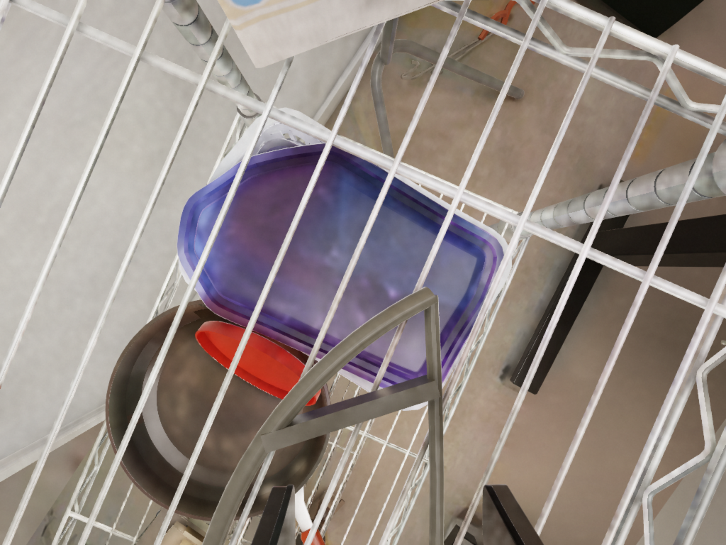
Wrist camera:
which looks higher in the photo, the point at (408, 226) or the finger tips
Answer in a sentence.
The point at (408, 226) is higher in the photo.
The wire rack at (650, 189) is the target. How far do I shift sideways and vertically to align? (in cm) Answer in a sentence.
The planar move that aligns the end effector with the wire rack at (650, 189) is 18.0cm right and 12.8cm up.
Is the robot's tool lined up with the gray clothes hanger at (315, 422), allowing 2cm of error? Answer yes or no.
no
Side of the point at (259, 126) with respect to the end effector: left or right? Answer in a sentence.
To center on the point at (259, 126), the arm must translate left.
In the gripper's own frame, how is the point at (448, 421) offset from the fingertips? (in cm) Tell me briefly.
It's 9.9cm right, 12.3cm down and 33.5cm forward.
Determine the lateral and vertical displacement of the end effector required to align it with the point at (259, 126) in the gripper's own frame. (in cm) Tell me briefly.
You'd move 5.3cm left and 13.8cm up.
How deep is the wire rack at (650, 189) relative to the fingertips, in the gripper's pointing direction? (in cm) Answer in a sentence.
Counting only the direction the gripper points, the wire rack at (650, 189) is ahead of the jaw tips by 12.4cm.
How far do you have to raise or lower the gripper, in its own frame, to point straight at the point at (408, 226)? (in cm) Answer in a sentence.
The up/down move of the end effector in its own frame that lines it up with the point at (408, 226) is 11.1cm up.
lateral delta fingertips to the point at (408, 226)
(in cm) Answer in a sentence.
The horizontal offset in the image from the tool tip to the point at (408, 226) is 3.3cm right.
